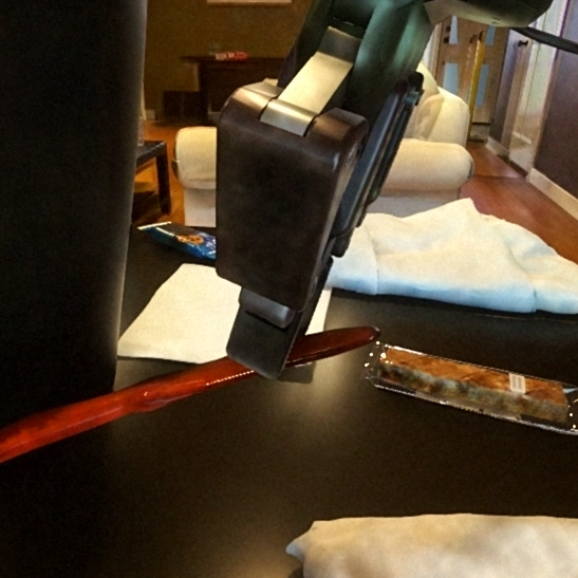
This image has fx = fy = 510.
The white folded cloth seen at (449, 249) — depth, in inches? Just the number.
21.7
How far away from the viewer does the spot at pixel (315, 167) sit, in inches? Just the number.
3.8
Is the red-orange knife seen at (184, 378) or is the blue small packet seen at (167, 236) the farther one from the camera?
blue small packet
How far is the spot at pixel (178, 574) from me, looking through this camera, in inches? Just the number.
9.9
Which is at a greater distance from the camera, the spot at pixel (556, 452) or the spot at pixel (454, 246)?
spot at pixel (454, 246)
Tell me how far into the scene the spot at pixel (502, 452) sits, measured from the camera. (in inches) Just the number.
12.9
